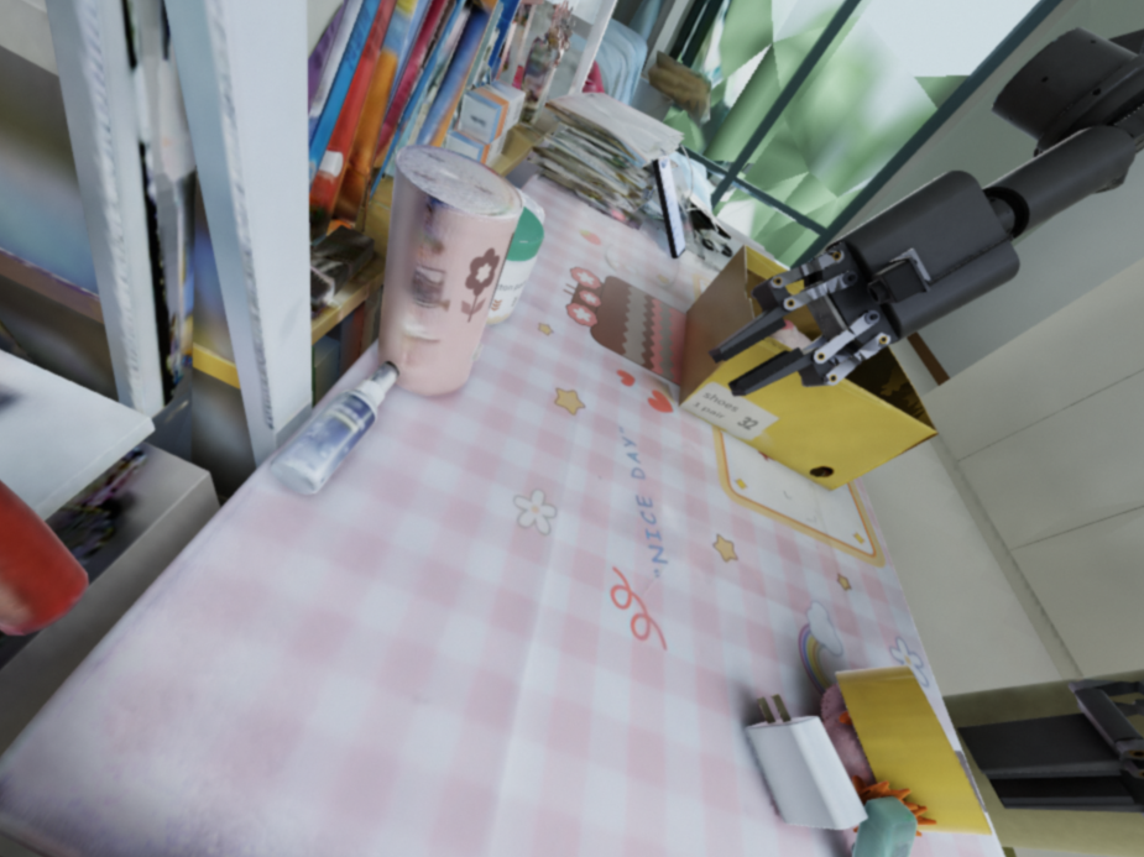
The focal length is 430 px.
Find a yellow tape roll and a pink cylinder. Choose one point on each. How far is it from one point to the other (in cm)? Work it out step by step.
Yellow tape roll: at (877, 701), depth ~ 27.5 cm
Pink cylinder: at (440, 262), depth ~ 27.3 cm
Gap in the image plane ~ 39.8 cm
Depth gap = 27.5 - 27.3 = 0.2 cm
Straight-line distance = sqrt(gap in the image plane**2 + depth gap**2) = sqrt(39.8**2 + 0.2**2) = 39.8 cm
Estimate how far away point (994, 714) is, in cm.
51.4
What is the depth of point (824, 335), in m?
0.360
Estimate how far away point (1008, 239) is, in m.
0.313
